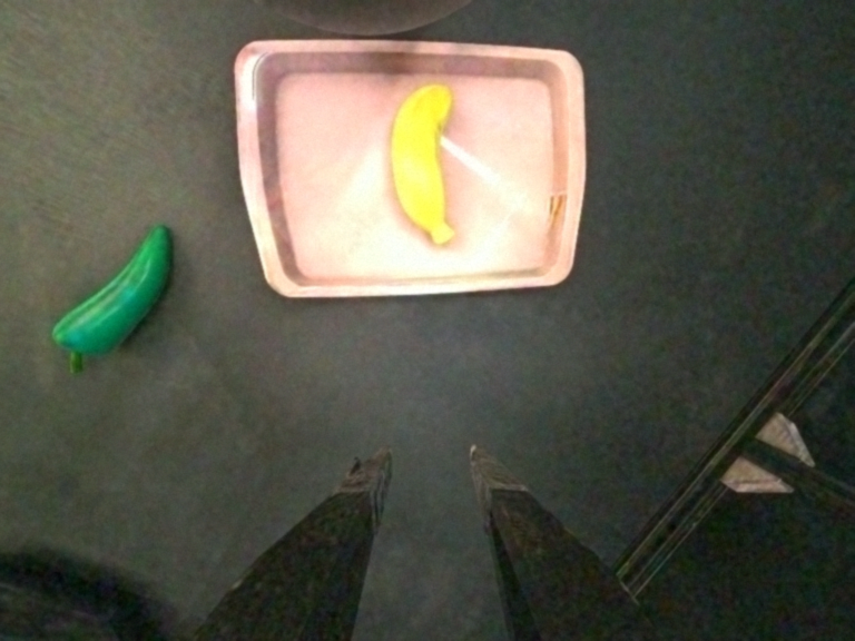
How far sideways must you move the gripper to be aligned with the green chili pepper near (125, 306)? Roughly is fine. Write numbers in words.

left by nineteen centimetres

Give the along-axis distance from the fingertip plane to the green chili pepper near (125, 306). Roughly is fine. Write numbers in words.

seven centimetres

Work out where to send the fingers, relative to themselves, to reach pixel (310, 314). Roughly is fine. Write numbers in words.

left by nine centimetres, up by two centimetres and forward by ten centimetres

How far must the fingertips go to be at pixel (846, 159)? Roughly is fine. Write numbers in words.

forty centimetres

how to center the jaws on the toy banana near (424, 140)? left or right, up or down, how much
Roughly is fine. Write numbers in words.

left by zero centimetres and up by thirteen centimetres

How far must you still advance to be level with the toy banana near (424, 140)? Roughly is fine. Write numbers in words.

ten centimetres

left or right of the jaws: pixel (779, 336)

right

